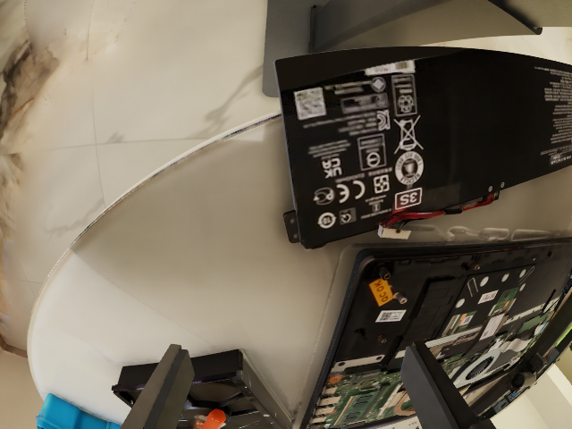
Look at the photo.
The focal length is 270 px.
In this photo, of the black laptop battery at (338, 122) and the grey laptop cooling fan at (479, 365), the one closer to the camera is the black laptop battery.
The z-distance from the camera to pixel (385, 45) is fifty-three centimetres.
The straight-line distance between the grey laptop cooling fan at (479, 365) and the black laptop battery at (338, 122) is thirty-one centimetres.
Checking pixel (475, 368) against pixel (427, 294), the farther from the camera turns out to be pixel (475, 368).
